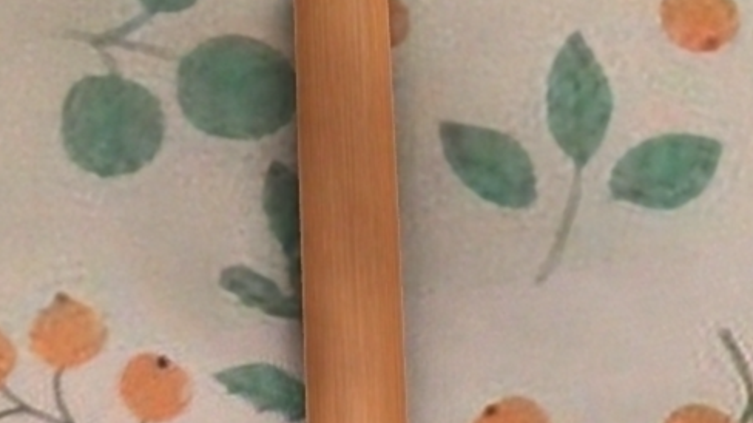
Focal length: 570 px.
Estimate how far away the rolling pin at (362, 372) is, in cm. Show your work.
Physical span ≈ 2.5 cm
Edge pixels: (305, 375), (405, 371)
Span in pixels = √((405 - 305)² + (375 - 371)²) = 100 px
Distance = focal length × physical span / span in pixels = 570 × 2.5 / 100 = 14.2 cm
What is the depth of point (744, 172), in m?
0.167
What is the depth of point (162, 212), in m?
0.164
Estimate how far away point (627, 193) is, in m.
0.166
